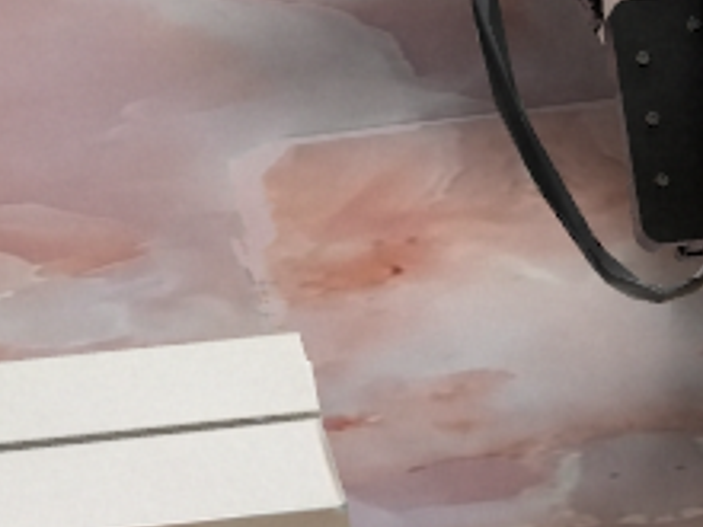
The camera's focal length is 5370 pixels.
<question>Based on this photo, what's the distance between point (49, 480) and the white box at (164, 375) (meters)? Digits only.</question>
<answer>0.05</answer>
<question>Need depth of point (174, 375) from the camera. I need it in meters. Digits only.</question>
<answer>1.32</answer>
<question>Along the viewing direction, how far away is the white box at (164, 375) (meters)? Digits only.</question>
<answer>1.32</answer>
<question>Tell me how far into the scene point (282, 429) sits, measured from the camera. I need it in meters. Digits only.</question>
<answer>1.29</answer>
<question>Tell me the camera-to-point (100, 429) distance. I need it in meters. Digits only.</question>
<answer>1.30</answer>
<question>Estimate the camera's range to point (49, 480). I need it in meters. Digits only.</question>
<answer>1.28</answer>
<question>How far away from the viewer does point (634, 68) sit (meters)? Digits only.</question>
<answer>1.37</answer>
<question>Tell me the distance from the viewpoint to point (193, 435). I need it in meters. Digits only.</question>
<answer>1.29</answer>
